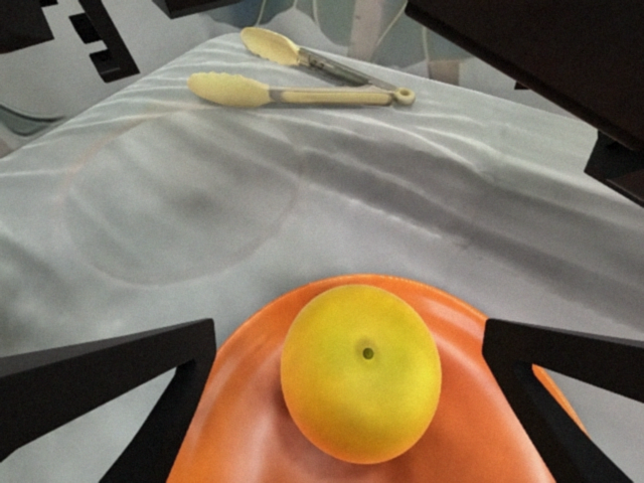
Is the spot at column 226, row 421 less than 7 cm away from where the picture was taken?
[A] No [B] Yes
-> A
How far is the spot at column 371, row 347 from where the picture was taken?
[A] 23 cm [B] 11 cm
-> B
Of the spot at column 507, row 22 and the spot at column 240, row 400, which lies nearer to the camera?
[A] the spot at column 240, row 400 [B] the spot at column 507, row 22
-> B
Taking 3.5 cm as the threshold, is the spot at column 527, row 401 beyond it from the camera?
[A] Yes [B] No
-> A
